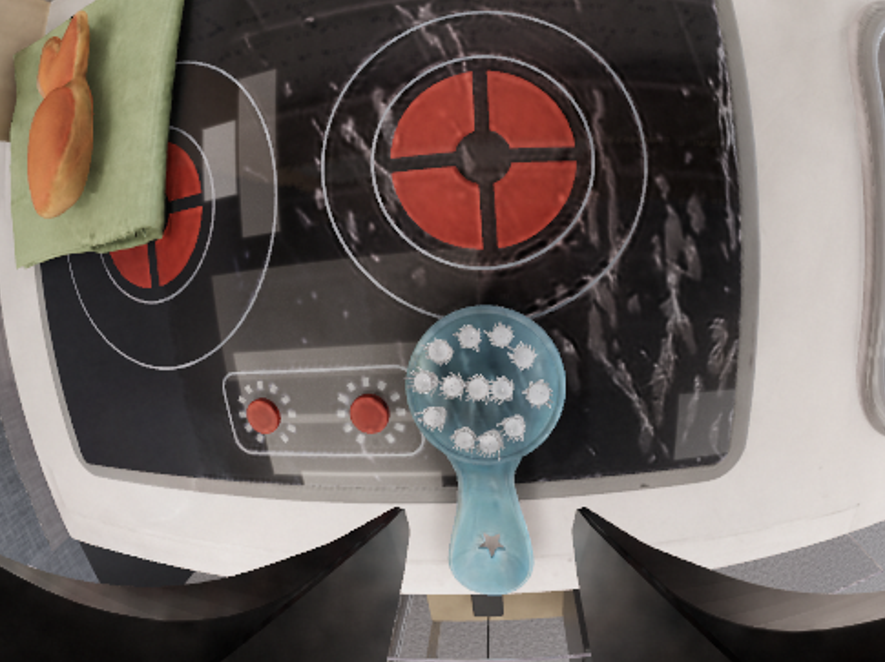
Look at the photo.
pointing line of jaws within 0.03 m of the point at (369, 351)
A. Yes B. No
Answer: B
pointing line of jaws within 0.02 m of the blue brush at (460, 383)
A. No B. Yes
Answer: A
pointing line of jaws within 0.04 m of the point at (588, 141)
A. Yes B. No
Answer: B
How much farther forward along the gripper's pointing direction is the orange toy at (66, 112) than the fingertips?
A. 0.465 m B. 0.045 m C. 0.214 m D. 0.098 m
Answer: B
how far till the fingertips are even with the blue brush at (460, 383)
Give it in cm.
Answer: 1.1 cm
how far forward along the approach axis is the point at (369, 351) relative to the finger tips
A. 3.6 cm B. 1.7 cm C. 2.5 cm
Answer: A
